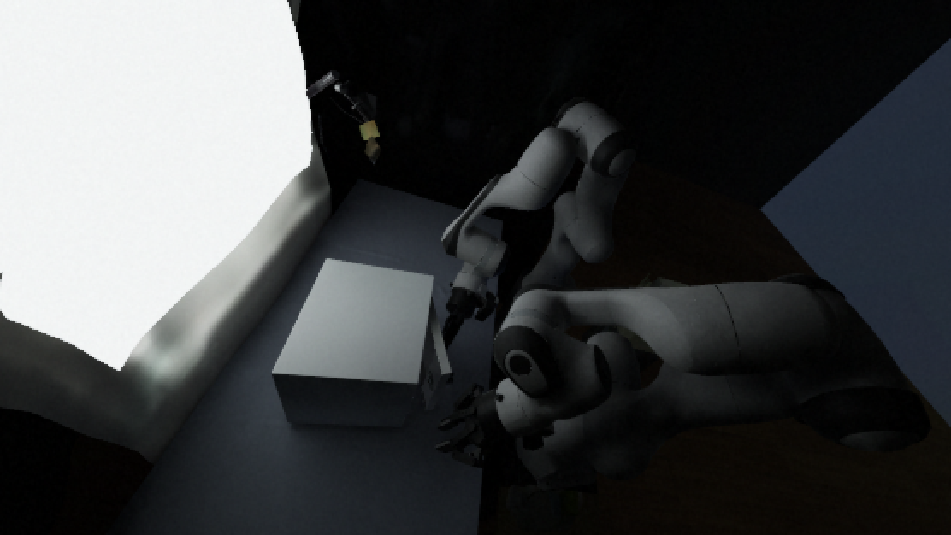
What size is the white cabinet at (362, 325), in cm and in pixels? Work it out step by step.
True size ≈ 34.4 cm
Edge pixels: (359, 425), (365, 265)
Size in pixels = √((365 - 359)² + (425 - 265)²) = 160 px
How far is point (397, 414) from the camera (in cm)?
67.7
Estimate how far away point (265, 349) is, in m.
0.750
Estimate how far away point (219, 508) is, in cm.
55.9
